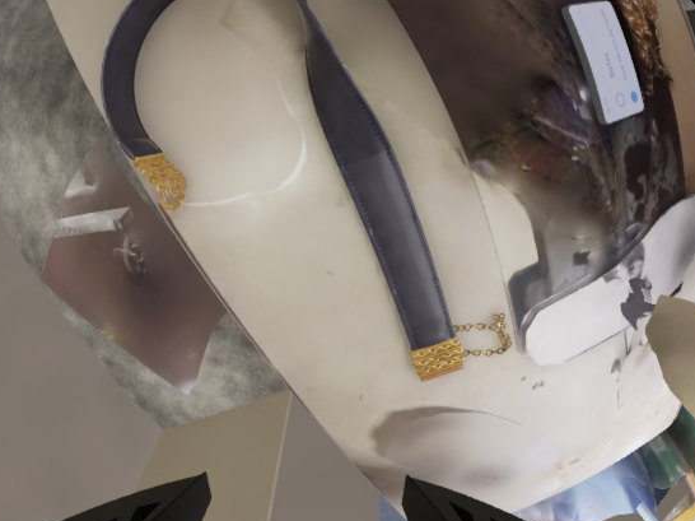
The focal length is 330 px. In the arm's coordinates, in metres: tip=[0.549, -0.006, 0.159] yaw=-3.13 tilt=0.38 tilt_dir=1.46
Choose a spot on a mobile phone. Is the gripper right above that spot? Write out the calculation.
Mobile phone: at (609, 94)
Spot straight below the gripper: (328, 264)
Error right in the image ≈ 0.186 m
Error up in the image ≈ 0.138 m
Image right, in the arm's axes = (cos(yaw), sin(yaw)) = (cos(-3.13), sin(-3.13)) = (-1.000, -0.012)
Image up, in the arm's axes = (-sin(yaw), cos(yaw)) = (0.012, -1.000)
Move = error right * image right + error up * image up = 0.186 * (-1.000, -0.012) + 0.138 * (0.012, -1.000) = (-0.184, -0.140) m
New position = tip + move = (0.549, -0.006) + (-0.184, -0.140) = (0.365, -0.146) m
Length of the move = sqrt((-0.184)^2 + (-0.140)^2) = 0.231 m
Lined up (within 0.02 m)? 0.231 >= 0.02, so no
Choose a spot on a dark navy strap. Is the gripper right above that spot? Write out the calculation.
Dark navy strap: at (341, 129)
Spot straight below the gripper: (328, 264)
Error right in the image ≈ 0.008 m
Error up in the image ≈ 0.084 m
Image right, in the arm's axes = (cos(yaw), sin(yaw)) = (cos(-3.13), sin(-3.13)) = (-1.000, -0.012)
Image up, in the arm's axes = (-sin(yaw), cos(yaw)) = (0.012, -1.000)
Move = error right * image right + error up * image up = 0.008 * (-1.000, -0.012) + 0.084 * (0.012, -1.000) = (-0.007, -0.084) m
New position = tip + move = (0.549, -0.006) + (-0.007, -0.084) = (0.542, -0.090) m
Length of the move = sqrt((-0.007)^2 + (-0.084)^2) = 0.084 m
Lined up (within 0.02 m)? 0.084 >= 0.02, so no
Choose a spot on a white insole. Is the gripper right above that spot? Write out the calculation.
White insole: at (565, 328)
Spot straight below the gripper: (328, 264)
Error right in the image ≈ 0.194 m
Error up in the image ≈ -0.043 m
Image right, in the arm's axes = (cos(yaw), sin(yaw)) = (cos(-3.13), sin(-3.13)) = (-1.000, -0.012)
Image up, in the arm's axes = (-sin(yaw), cos(yaw)) = (0.012, -1.000)
Move = error right * image right + error up * image up = 0.194 * (-1.000, -0.012) + (-0.043) * (0.012, -1.000) = (-0.195, 0.041) m
New position = tip + move = (0.549, -0.006) + (-0.195, 0.041) = (0.354, 0.035) m
Length of the move = sqrt((-0.195)^2 + 0.041^2) = 0.199 m
Lined up (within 0.02 m)? 0.199 >= 0.02, so no
